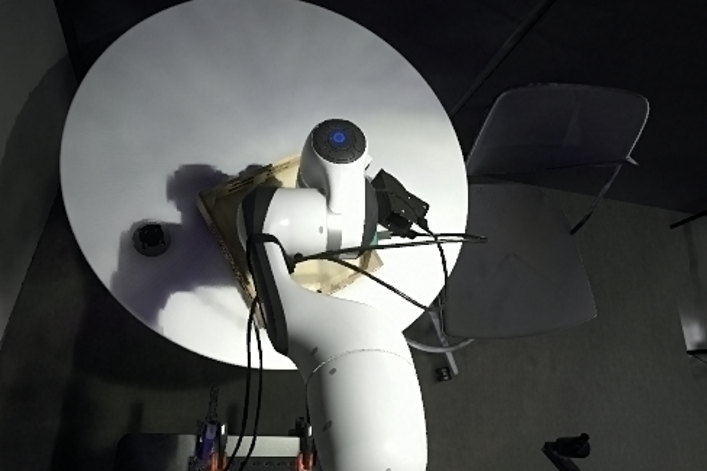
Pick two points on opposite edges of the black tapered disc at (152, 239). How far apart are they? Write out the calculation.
Actual size ~ 7.3 cm
Edge pixels: (132, 239), (170, 239)
Size in pixels = 170 - 132 = 38 px
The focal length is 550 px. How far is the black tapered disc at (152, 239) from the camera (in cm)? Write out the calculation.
Depth = focal length * actual size / size in pixels = 550 * 7.3 / 38 = 105.7 cm
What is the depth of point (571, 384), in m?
2.44
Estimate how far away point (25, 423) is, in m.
1.87
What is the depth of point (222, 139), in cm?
120.1
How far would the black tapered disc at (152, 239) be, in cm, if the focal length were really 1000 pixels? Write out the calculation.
Depth = focal length * actual size / size in pixels = 1000 * 7.3 / 38 = 192.1 cm
